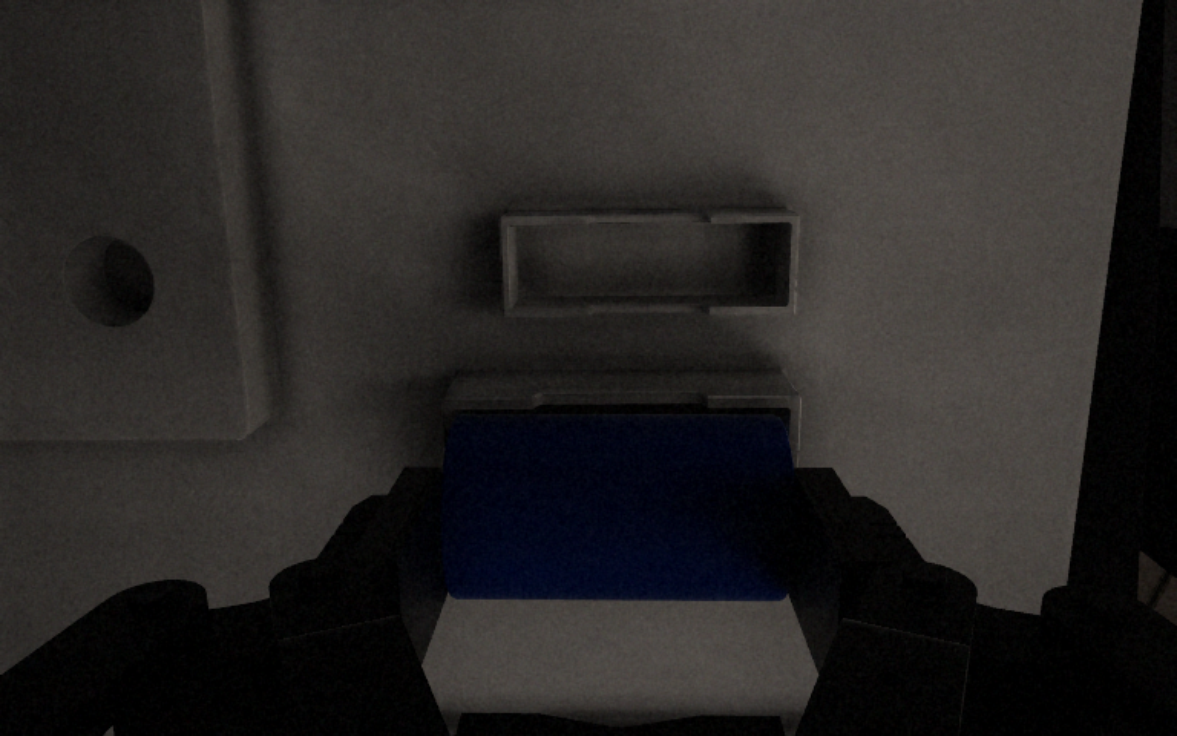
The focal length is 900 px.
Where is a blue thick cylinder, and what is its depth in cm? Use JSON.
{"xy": [647, 543], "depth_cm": 14.5}
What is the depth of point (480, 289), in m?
0.180
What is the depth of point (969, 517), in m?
0.189
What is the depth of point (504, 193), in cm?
17.5
